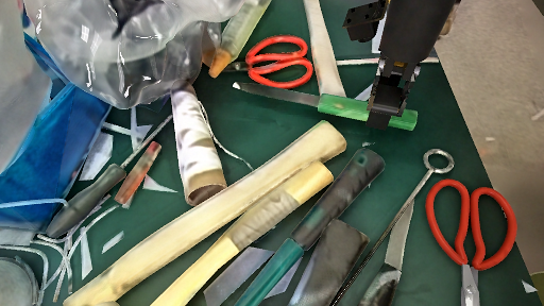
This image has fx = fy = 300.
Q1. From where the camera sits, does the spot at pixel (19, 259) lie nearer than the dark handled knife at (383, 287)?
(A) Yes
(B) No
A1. B

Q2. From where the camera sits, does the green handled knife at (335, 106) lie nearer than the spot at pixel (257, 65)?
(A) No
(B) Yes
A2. B

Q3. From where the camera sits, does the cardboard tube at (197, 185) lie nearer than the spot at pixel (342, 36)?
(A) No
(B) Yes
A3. B

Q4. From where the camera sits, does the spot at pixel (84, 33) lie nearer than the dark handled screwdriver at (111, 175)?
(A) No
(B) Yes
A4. B

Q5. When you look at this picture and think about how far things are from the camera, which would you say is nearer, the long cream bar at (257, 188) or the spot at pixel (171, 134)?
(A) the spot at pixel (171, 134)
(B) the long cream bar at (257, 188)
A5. B

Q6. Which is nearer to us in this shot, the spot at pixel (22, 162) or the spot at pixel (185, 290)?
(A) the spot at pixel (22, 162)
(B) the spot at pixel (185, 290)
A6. B

